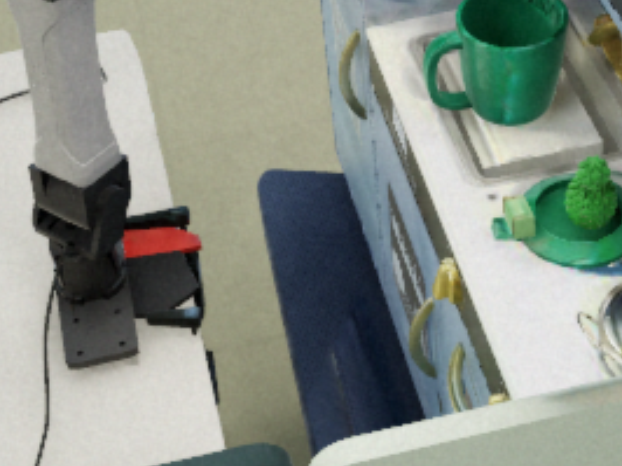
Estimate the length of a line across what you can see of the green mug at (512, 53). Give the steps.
True size ~ 10.7 cm
Edges: (443, 32), (560, 68)
Size in pixels = sqrt((560 - 443)**2 + (68 - 32)**2) = 122 px
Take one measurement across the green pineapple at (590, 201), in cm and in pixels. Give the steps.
True size ~ 5.6 cm
Edges: (579, 163), (598, 226)
Size in pixels = sqrt((598 - 579)**2 + (226 - 163)**2) = 66 px
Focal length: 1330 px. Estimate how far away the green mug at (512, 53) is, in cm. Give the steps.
Distance from the camera = focal length * true size / size in pixels = 1330 * 10.7 / 122 = 116.6 cm
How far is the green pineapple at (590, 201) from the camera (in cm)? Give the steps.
Distance from the camera = focal length * true size / size in pixels = 1330 * 5.6 / 66 = 112.8 cm
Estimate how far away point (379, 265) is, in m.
1.604
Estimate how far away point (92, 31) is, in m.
1.125
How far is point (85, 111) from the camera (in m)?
1.156
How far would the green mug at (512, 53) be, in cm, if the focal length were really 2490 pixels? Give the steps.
Distance from the camera = focal length * true size / size in pixels = 2490 * 10.7 / 122 = 218.4 cm
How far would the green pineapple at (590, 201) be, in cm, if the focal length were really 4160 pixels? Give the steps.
Distance from the camera = focal length * true size / size in pixels = 4160 * 5.6 / 66 = 353.0 cm
